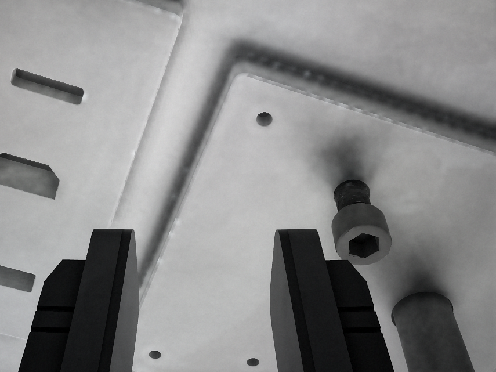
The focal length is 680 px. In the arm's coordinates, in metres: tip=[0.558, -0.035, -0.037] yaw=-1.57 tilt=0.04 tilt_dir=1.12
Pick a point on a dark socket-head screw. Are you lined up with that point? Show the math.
Dark socket-head screw: at (362, 223)
Spot straight below the gripper: (211, 112)
Offset right in the picture ≈ 0.034 m
Offset up in the picture ≈ -0.012 m
Picture right, in the arm's axes = (cos(yaw), sin(yaw)) = (cos(-1.57), sin(-1.57)) = (0.001, -1.000)
Picture up, in the arm's axes = (-sin(yaw), cos(yaw)) = (1.000, 0.001)
Move = offset right × picture right + offset up × picture up = 0.034 × (0.001, -1.000) + (-0.012) × (1.000, 0.001) = (-0.012, -0.034) m
Target = tip + move = (0.558, -0.035) + (-0.012, -0.034) = (0.546, -0.069) m
Distance to move = √((-0.012)² + (-0.034)²) = 0.036 m
Lined up (within 0.02 m)? 0.036 ≥ 0.02, so no
